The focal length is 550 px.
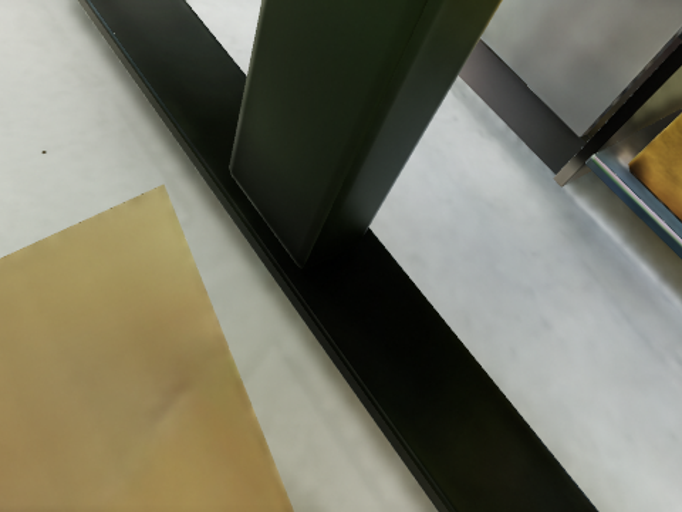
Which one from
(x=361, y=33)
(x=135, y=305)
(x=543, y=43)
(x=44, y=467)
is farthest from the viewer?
(x=543, y=43)

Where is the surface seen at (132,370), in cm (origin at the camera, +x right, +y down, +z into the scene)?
(-6.4, 3.5, 16.4)

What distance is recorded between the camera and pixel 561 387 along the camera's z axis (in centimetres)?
37.5

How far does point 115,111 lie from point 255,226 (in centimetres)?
15.9

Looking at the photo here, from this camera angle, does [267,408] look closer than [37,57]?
Yes

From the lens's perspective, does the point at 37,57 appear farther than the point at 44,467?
Yes

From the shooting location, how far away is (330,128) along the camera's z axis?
0.779 feet

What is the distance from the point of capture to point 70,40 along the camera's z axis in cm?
41.5

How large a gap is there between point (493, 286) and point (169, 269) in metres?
0.28

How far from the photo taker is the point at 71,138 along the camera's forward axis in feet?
1.20

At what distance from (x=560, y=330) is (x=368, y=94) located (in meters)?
0.27

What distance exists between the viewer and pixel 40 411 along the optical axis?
0.15 meters

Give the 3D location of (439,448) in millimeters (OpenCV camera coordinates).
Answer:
(50, 98, 282)

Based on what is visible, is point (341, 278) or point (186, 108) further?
point (186, 108)

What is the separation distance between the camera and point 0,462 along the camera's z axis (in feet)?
0.46

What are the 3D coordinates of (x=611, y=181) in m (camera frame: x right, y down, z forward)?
(0.216, -0.060, 0.450)

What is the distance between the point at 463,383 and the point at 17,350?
226 mm

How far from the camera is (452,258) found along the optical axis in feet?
1.34

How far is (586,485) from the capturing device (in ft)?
1.12

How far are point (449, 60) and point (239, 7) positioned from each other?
35.0 centimetres

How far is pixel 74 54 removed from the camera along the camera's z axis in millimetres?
409

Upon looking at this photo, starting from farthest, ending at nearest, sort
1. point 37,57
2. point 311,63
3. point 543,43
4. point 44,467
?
1. point 543,43
2. point 37,57
3. point 311,63
4. point 44,467

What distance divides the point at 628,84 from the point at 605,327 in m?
0.18
